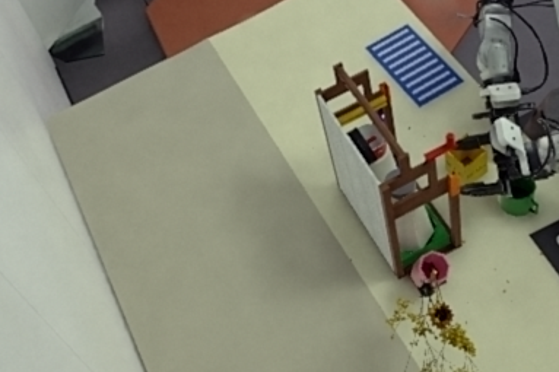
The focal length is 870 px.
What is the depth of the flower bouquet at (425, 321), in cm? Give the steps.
Real span ≈ 6.4 cm
Endpoints: (411, 329), (452, 309)
Span in the image = √((452 − 411)² + (329 − 309)²) = 46 px
Depth = focal length × real span ÷ span in the image = 870 × 6.4 ÷ 46 = 121.0 cm
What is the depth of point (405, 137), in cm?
162.4
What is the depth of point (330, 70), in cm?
176.4
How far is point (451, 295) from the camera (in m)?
1.413
